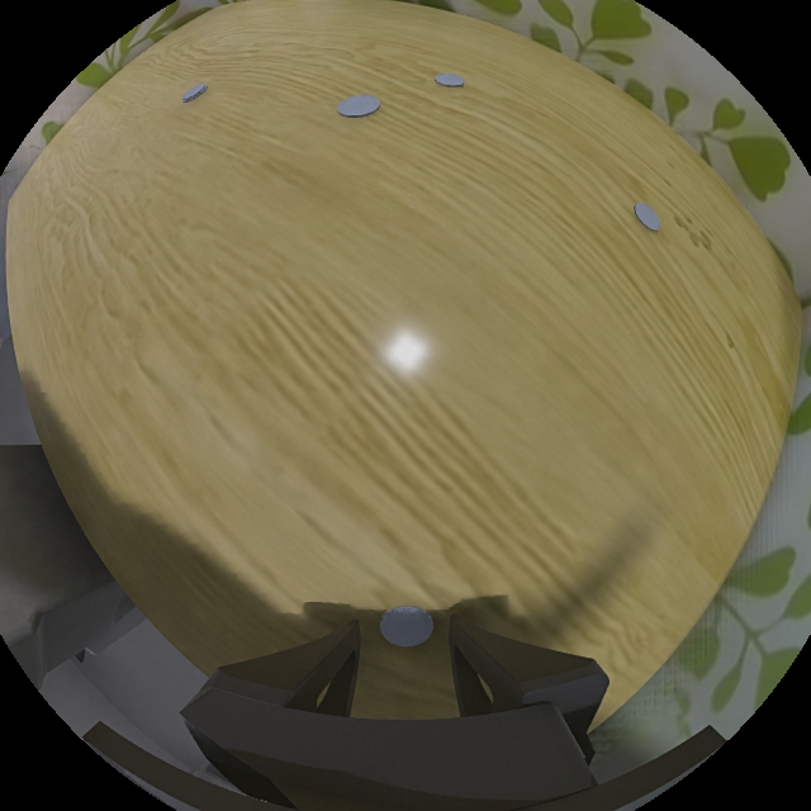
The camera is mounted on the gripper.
lateral and vertical fingertip move to the spot at pixel (140, 602)	Left: 152 mm, then down: 21 mm.
the spot at pixel (472, 383) offset from gripper (L/R)	Right: 26 mm.
Tool tip up/down in camera frame to the spot at pixel (472, 383)	Up.
tool-frame move to the spot at pixel (422, 214)	Right: 8 mm, then up: 177 mm, then forward: 5 mm.
depth to the spot at pixel (140, 602)	114 mm.
forward gap from the fingertips along the gripper's axis to the spot at pixel (472, 383)	5 mm.
